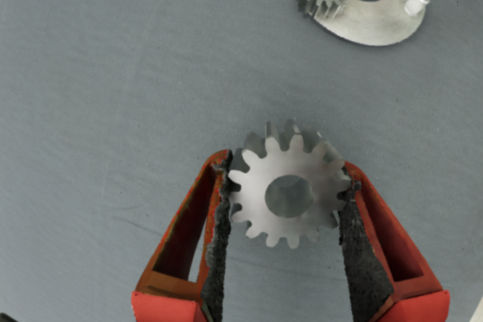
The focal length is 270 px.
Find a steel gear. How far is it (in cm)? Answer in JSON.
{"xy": [280, 158], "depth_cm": 8.1}
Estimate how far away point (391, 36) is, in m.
0.213
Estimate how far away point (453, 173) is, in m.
0.223
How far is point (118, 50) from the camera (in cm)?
20.5
